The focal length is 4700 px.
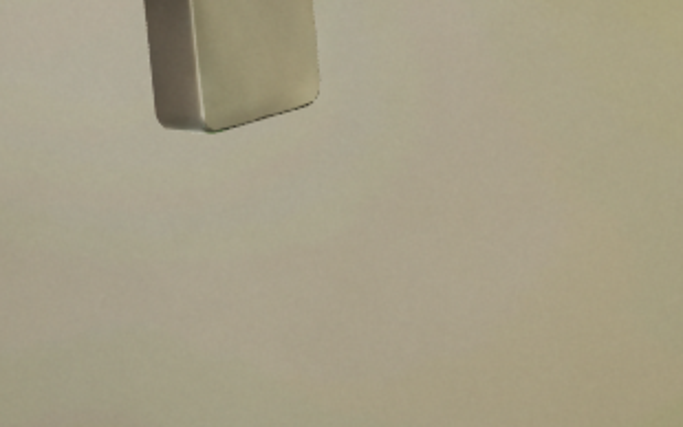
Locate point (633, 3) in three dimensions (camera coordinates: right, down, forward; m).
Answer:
(0.082, -0.059, 1.324)

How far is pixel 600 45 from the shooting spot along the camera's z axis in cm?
130.4

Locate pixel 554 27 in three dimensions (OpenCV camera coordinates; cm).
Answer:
(6.0, -5.2, 131.4)

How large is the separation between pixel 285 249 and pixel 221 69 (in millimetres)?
723

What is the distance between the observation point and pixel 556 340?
3.862ft

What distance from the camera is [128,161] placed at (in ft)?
4.15

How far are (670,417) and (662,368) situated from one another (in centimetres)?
2.2

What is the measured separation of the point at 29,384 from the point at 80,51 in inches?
6.65

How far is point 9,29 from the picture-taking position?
1.33m

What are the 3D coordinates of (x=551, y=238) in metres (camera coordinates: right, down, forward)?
(0.055, 0.007, 1.218)

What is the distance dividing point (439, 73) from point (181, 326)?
0.460 feet

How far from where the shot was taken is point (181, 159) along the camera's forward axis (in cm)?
126.4

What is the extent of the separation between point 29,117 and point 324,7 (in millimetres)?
97

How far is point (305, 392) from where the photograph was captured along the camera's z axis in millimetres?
1164

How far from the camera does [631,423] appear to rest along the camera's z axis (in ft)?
3.75

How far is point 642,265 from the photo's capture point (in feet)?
3.95

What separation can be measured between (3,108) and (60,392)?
14.5 cm

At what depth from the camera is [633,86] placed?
4.210 feet
